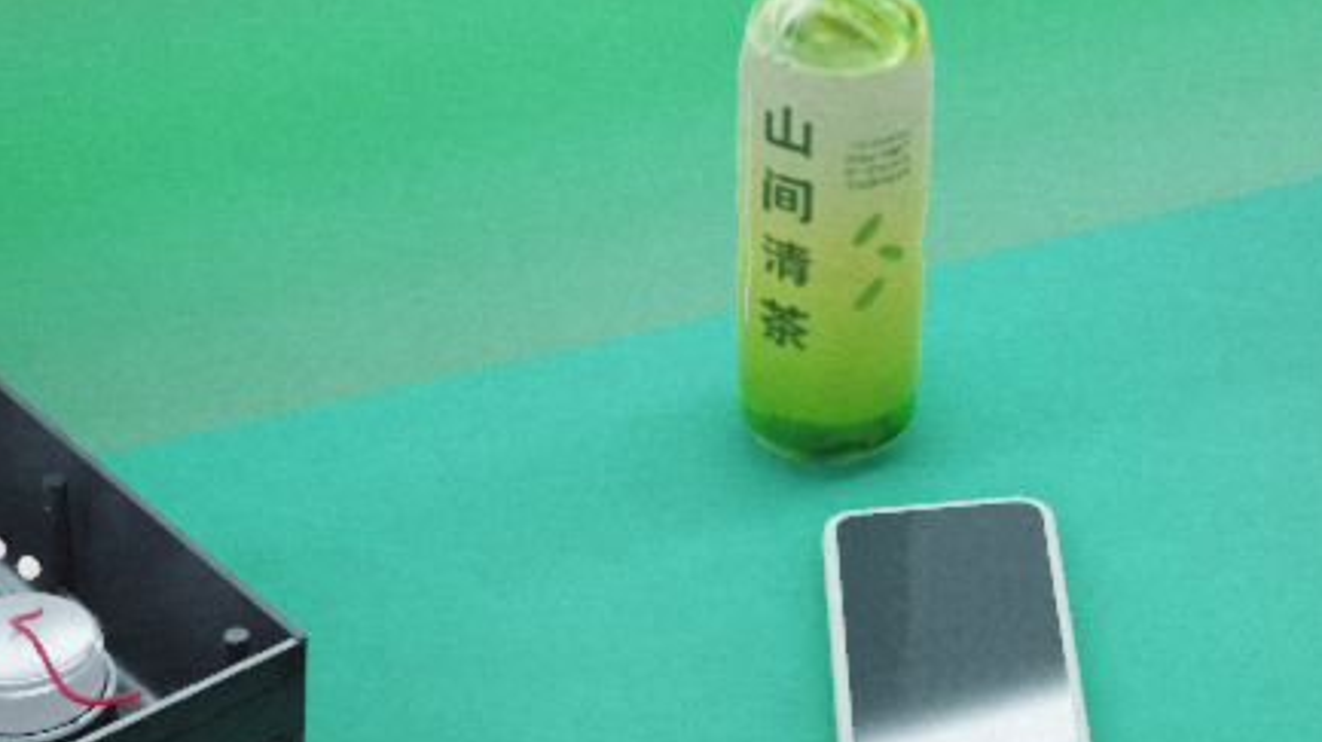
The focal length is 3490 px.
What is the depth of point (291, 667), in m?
0.91
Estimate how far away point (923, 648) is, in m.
1.09
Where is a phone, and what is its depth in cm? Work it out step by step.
Location: (957, 667)
Edges: (833, 674), (1077, 655)
Span in the image = √((1077 - 833)² + (674 - 655)²) = 245 px
Actual span ≈ 7.7 cm
Depth = focal length · actual span / span in the image = 3490 · 7.7 / 245 = 109.7 cm
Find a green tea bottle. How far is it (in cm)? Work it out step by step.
Location: (798, 126)
Edges: (735, 164), (931, 171)
Span in the image = √((931 - 735)² + (171 - 164)²) = 196 px
Actual span ≈ 6.5 cm
Depth = focal length · actual span / span in the image = 3490 · 6.5 / 196 = 115.7 cm
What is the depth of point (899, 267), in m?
1.16
